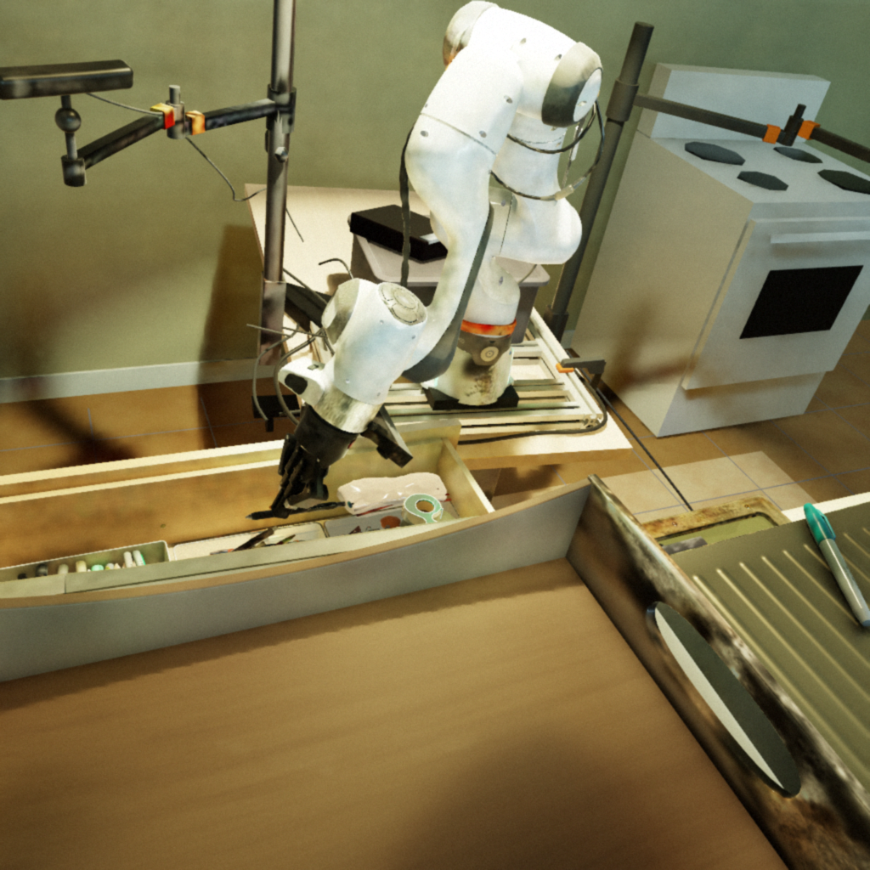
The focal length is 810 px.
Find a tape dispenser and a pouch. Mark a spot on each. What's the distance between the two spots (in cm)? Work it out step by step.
Tape dispenser: pixel (423, 505), depth ≈ 132.8 cm
Pouch: pixel (388, 495), depth ≈ 132.5 cm
Gap across the image ≈ 5.9 cm
Depth gap = 132.8 - 132.5 = 0.3 cm
Total distance = √(gap across the image² + depth gap²) = √(5.9² + 0.3²) = 5.9 cm
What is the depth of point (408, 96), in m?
2.506
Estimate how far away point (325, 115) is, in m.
2.439
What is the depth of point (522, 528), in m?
0.621
